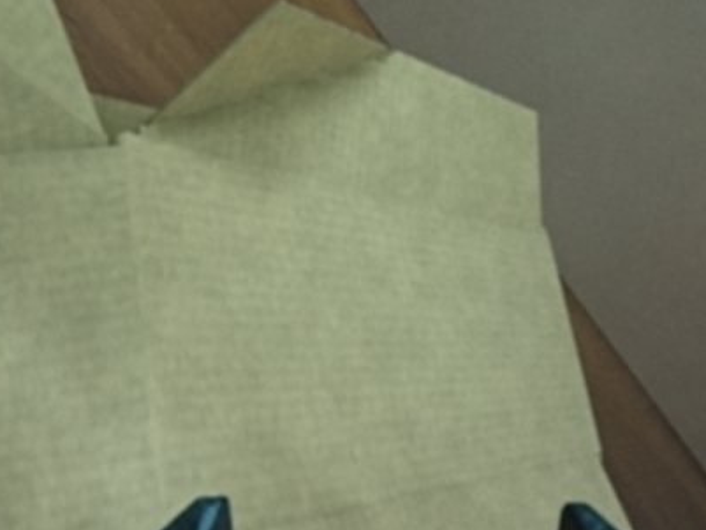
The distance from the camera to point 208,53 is 40.5 cm.
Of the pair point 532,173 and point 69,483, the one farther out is point 532,173.
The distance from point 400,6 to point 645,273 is 25.0 cm.
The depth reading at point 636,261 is 54.0 cm.
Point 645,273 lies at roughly 54.3 cm from the camera.
